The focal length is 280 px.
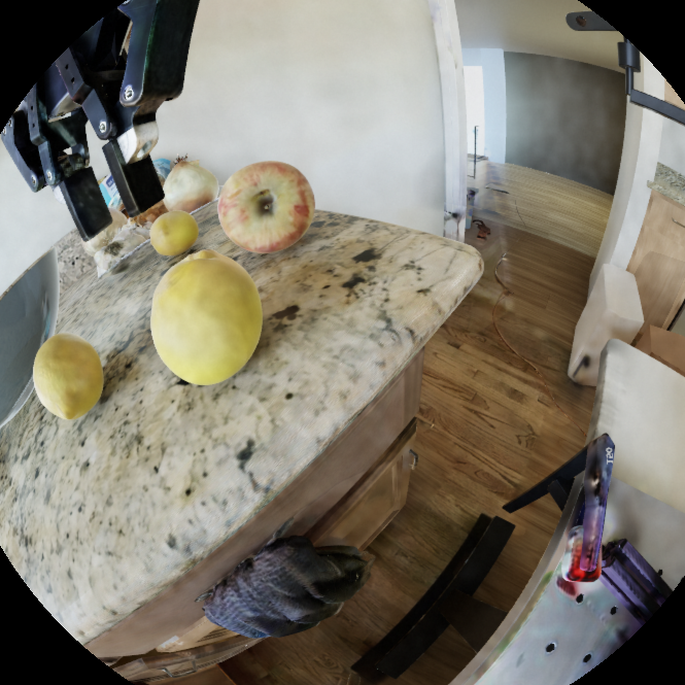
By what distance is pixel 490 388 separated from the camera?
1.089 m

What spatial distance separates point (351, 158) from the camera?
0.833m

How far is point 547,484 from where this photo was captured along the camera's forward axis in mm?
192

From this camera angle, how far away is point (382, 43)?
615mm

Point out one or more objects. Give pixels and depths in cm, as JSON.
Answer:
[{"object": "round yellow fruit", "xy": [182, 235], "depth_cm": 27.3}, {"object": "white box", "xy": [620, 292], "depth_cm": 75.8}, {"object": "dark dish towel", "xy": [269, 608], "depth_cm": 14.4}]

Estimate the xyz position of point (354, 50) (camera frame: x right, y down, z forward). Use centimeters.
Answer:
(2.9, -98.5, 58.1)

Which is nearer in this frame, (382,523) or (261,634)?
(261,634)

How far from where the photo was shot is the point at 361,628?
0.554 metres

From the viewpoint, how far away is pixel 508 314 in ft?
4.484

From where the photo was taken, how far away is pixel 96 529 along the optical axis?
8.4 cm

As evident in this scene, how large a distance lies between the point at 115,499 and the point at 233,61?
0.851 metres

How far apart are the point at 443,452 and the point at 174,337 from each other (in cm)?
104.1

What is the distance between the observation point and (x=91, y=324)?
0.234 m

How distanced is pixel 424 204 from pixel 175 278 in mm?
1438

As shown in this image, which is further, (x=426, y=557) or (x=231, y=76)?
(x=426, y=557)

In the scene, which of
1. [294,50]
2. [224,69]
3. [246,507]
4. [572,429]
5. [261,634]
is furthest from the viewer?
[572,429]

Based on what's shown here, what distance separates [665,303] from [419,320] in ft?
5.563

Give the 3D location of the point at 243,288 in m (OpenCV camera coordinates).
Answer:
(-0.045, -0.024, 0.122)
